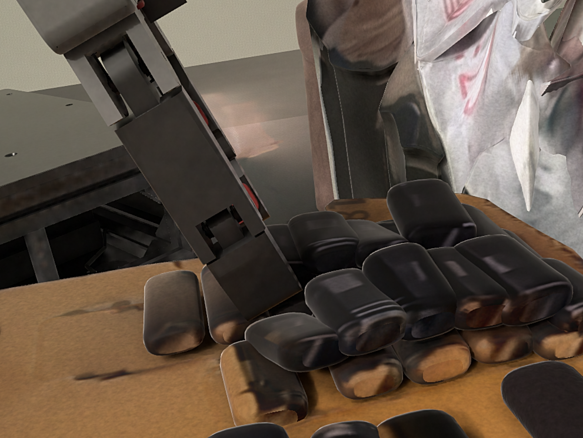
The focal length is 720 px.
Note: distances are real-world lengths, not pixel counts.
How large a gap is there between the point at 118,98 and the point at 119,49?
2.9cm

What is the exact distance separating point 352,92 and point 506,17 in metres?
0.283

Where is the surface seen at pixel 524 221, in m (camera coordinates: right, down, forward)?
(0.236, 0.002, 0.729)

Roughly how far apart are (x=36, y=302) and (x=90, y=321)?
6.1 centimetres

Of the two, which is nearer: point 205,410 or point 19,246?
point 205,410

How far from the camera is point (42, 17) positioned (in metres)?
0.333

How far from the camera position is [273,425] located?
1.030ft

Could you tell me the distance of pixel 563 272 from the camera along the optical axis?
42.4cm

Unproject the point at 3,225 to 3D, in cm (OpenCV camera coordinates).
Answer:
(-25.3, 0.5, 63.0)

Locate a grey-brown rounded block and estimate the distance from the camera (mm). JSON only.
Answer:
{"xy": [163, 318], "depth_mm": 445}

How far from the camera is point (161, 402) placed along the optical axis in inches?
15.89

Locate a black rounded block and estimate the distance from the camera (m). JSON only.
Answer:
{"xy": [434, 222], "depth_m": 0.444}

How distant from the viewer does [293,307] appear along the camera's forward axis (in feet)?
1.456

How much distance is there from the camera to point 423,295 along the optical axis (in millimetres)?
384

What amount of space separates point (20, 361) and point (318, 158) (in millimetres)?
1026

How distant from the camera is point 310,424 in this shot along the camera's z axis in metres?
0.368

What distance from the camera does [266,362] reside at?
15.63 inches

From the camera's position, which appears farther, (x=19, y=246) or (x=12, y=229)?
(x=19, y=246)
